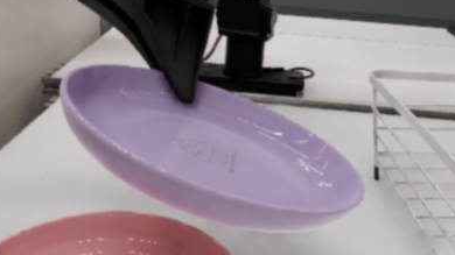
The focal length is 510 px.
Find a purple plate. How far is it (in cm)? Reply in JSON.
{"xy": [268, 165], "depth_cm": 35.0}
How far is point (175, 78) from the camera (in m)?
0.40
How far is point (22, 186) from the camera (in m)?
0.49
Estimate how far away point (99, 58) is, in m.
0.89
